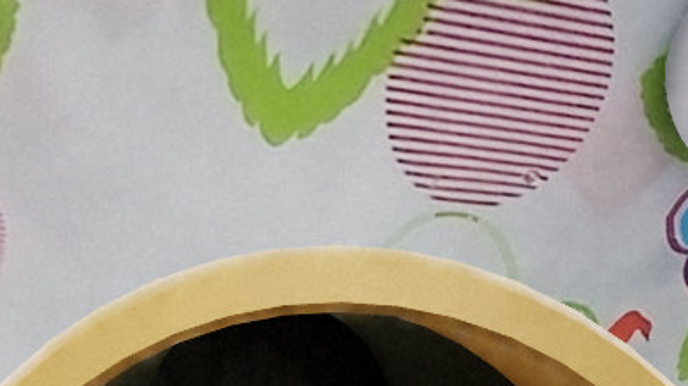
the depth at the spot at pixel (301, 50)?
approx. 0.167 m
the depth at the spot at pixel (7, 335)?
approx. 0.164 m
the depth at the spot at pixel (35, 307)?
approx. 0.164 m
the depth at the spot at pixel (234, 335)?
approx. 0.142 m
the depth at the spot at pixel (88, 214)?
approx. 0.162 m
